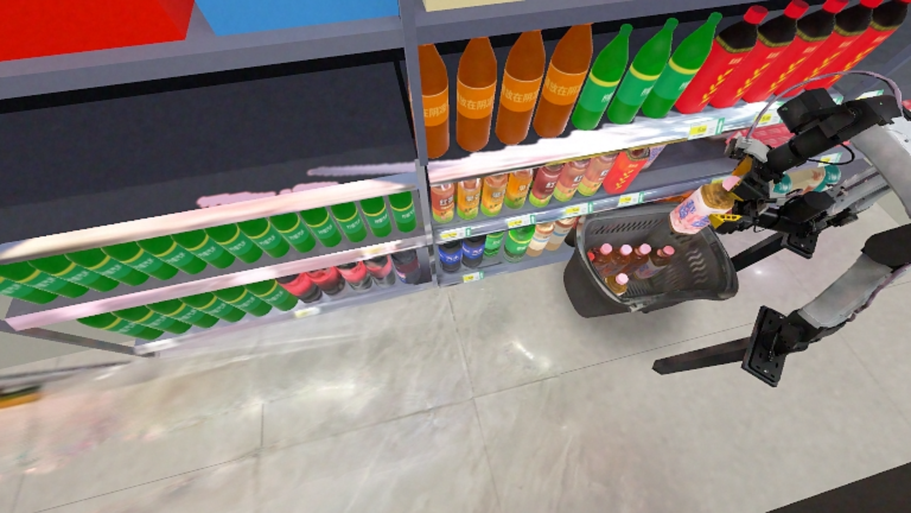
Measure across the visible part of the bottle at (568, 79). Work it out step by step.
Actual size ≈ 7.7 cm
Edge pixels: (546, 73), (582, 84)
Size in the image = √((582 - 546)² + (84 - 73)²) = 38 px
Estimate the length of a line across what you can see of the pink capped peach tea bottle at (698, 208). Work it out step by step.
Actual size ≈ 9.9 cm
Edge pixels: (689, 196), (709, 224)
Size in the image = √((709 - 689)² + (224 - 196)²) = 34 px
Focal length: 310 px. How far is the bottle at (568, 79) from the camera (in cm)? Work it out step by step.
Depth = focal length · actual size / size in the image = 310 · 7.7 / 38 = 62.8 cm
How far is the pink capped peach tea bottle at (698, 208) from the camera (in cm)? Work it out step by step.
Depth = focal length · actual size / size in the image = 310 · 9.9 / 34 = 90.3 cm
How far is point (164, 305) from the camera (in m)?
1.019
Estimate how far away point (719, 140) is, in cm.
117.6
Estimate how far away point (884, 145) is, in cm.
56.1
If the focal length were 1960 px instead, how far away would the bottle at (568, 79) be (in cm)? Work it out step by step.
Depth = focal length · actual size / size in the image = 1960 · 7.7 / 38 = 397.2 cm
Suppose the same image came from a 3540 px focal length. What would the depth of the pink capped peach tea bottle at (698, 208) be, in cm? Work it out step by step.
Depth = focal length · actual size / size in the image = 3540 · 9.9 / 34 = 1030.8 cm
